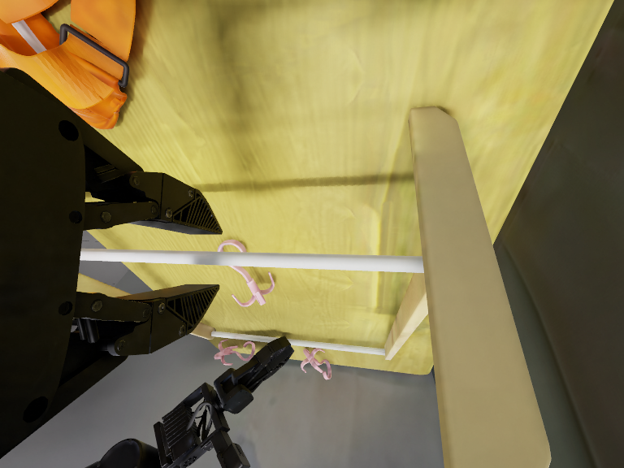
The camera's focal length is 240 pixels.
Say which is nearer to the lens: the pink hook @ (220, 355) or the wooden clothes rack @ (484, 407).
Checking the pink hook @ (220, 355) against the wooden clothes rack @ (484, 407), the one with less depth is the wooden clothes rack.
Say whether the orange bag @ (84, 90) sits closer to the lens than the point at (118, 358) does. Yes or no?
no
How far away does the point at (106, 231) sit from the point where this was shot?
Looking through the camera, the point at (106, 231) is about 395 millimetres away.
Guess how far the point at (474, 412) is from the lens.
Looking through the camera, the point at (474, 412) is about 90 millimetres away.
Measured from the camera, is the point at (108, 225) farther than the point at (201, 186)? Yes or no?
no
